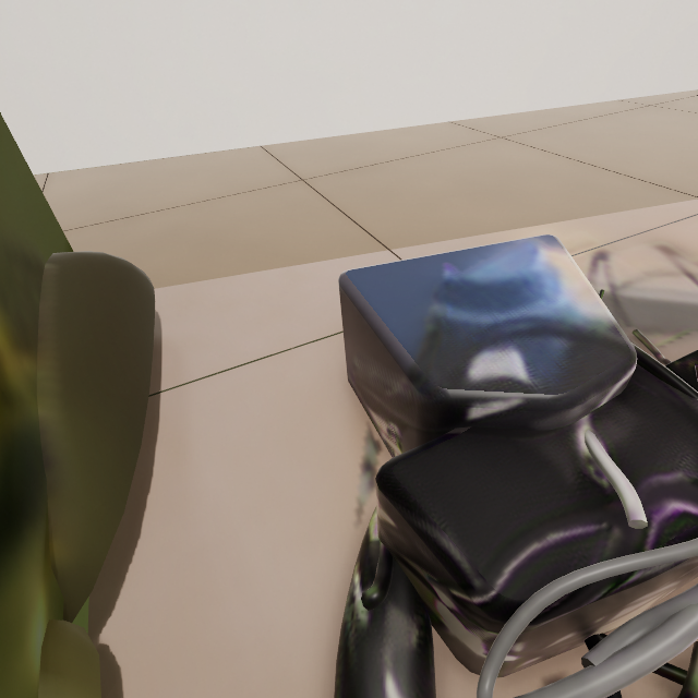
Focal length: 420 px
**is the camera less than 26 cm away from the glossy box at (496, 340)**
Yes

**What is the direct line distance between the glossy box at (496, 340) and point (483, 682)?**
13.3 cm

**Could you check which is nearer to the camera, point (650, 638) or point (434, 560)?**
Point (650, 638)

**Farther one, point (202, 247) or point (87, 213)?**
Point (87, 213)

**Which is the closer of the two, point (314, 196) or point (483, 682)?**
Point (483, 682)

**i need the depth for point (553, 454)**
17.5 cm

